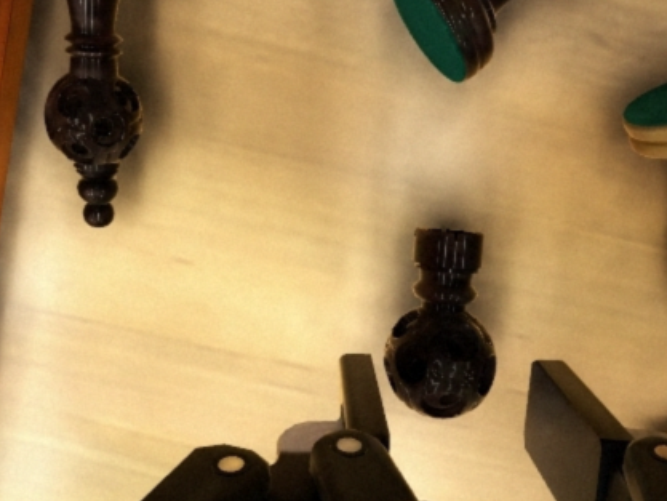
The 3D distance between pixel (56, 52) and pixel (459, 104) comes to 9.7cm.
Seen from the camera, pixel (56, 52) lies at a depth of 17.3cm.
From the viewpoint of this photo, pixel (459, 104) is 18.0cm away.
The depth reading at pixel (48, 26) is 17.1cm.
